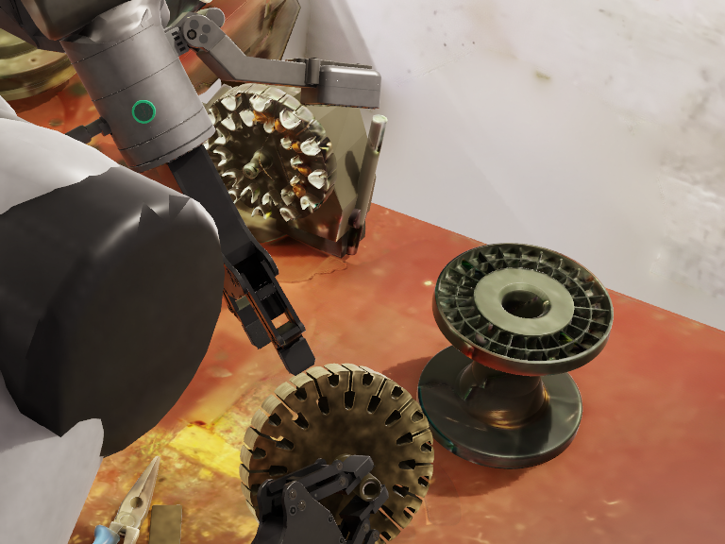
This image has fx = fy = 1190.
From this vantage point, how far off is the black wire spool at 497,383? Roughly is fine. -> 96 cm
Determine whether the blue handled pliers at 135,514 or the spot at 319,198 is closer to the camera. -> the blue handled pliers at 135,514
Tell me how far it is between the spot at 479,463 and the black wire spool at 497,383. Roughly is fine. -> 7 cm
